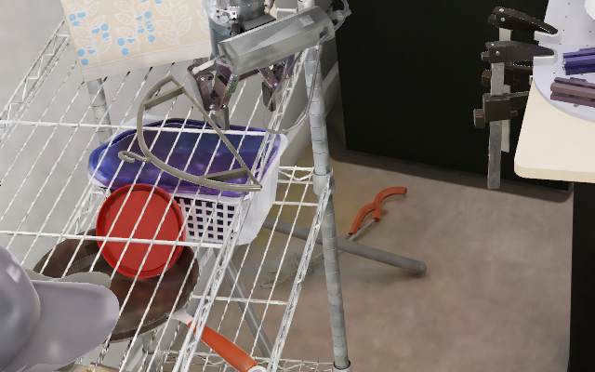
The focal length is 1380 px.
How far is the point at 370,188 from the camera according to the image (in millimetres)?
3375

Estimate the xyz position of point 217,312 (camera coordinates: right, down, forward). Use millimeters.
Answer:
(-178, 282, 3069)

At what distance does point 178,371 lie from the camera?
293.4 cm

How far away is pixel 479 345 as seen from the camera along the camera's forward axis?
114.43 inches

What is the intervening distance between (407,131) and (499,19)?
1.251 metres

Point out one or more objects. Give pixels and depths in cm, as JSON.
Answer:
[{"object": "wire rack", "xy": [321, 189], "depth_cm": 229.8}, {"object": "gray clothes hanger", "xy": [178, 90], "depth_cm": 195.0}]

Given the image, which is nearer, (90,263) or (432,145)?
(90,263)

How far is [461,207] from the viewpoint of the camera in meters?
3.279

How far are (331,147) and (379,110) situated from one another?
0.215m

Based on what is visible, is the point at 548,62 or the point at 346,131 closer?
the point at 548,62

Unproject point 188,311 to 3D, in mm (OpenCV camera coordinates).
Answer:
(-240, 275, 3044)

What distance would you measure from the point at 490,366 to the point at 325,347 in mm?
352

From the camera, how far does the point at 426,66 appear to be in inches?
127.04

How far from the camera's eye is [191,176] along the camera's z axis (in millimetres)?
1772

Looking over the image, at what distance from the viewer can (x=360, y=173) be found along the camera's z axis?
11.243 ft

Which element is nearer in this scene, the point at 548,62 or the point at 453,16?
the point at 548,62

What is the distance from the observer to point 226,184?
175.4cm

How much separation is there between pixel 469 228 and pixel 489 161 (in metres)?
1.061
